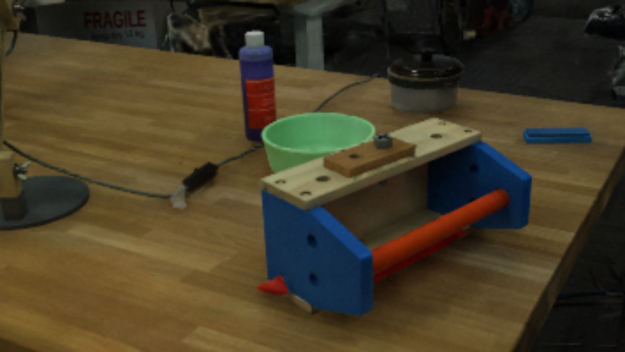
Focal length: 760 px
Operator: Using depth, how far is the grey pot at column 404, row 95 from the desk lamp at column 4, row 199?
Robot: 632 millimeters.
Operator: Judging from the image, how far is the wooden toy at column 324, row 215 from point column 215, row 161?
Robot: 449 millimeters.
Operator: Could you check which is nearer to the camera, the blue bottle at column 256, row 94 or the wooden toy at column 324, row 215?
Robot: The wooden toy.
Operator: Depth comparison between point column 161, row 291 and the grey pot at column 404, row 95: which is farther?
Robot: The grey pot at column 404, row 95.
Operator: distance camera the black pot lid at column 407, row 66
Robot: 1244 millimeters.
Operator: does the wooden block at column 360, row 157 sit further than 500 millimeters away from the lens
True or false?
Robot: True.
